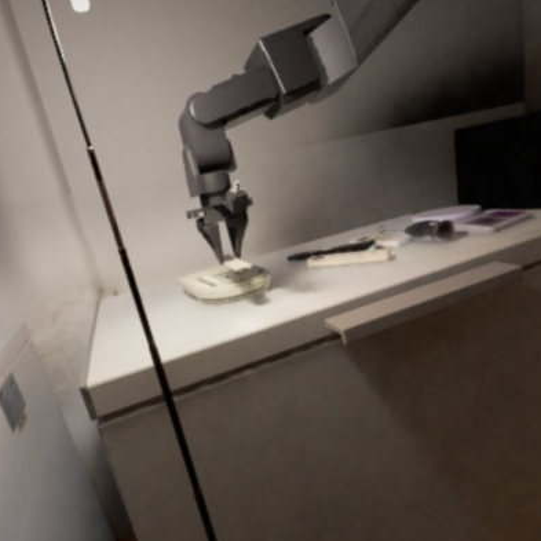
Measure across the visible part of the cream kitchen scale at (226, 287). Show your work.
Physical size: about 16.3 cm
Edge pixels: (190, 293), (269, 273)
Size in the image = sqrt((269 - 190)^2 + (293 - 273)^2) = 81 px
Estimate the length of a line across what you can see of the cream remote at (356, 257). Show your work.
Physical size: about 16.9 cm
Edge pixels: (307, 263), (390, 254)
Size in the image = sqrt((390 - 307)^2 + (263 - 254)^2) = 83 px
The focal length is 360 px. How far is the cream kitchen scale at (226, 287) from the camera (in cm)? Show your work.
Depth = focal length * physical size / size in the image = 360 * 16.3 / 81 = 72.4 cm
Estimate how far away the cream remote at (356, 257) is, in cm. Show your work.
Depth = focal length * physical size / size in the image = 360 * 16.9 / 83 = 73.3 cm
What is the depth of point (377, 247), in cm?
84.9
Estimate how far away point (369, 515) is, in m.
0.66
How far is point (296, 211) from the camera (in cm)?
129.5
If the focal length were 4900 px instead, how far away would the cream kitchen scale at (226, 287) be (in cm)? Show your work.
Depth = focal length * physical size / size in the image = 4900 * 16.3 / 81 = 986.0 cm
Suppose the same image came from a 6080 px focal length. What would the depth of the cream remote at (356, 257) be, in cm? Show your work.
Depth = focal length * physical size / size in the image = 6080 * 16.9 / 83 = 1238.0 cm
